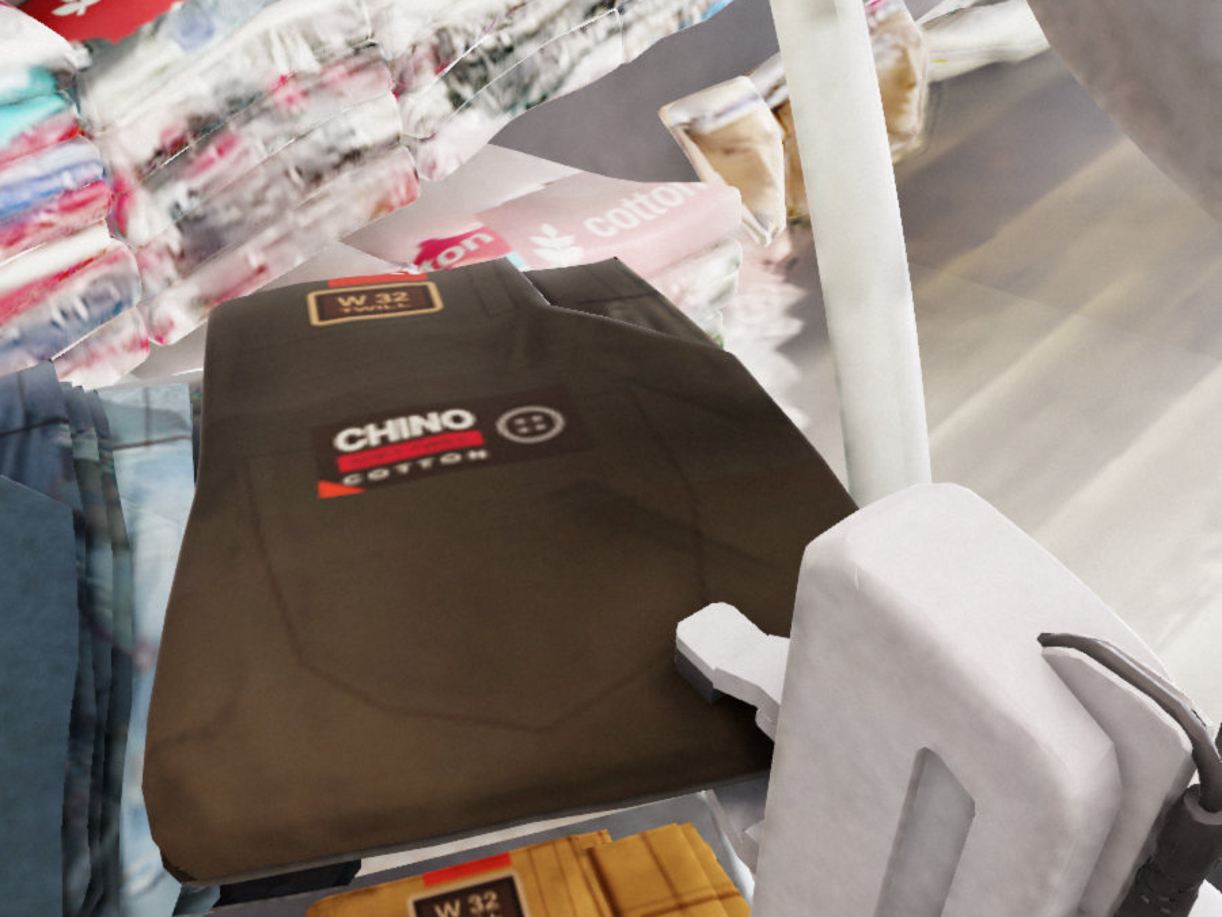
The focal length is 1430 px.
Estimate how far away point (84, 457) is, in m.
0.511
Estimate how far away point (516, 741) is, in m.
0.358
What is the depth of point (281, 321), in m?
0.520
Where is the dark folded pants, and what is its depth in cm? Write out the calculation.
Location: (530, 546)
Edge pixels: (168, 601), (837, 477)
Span in the image = √((837 - 168)² + (601 - 477)²) = 680 px
Real span ≈ 19.5 cm
Distance from the camera = focal length × real span / span in the image = 1430 × 19.5 / 680 = 41.0 cm
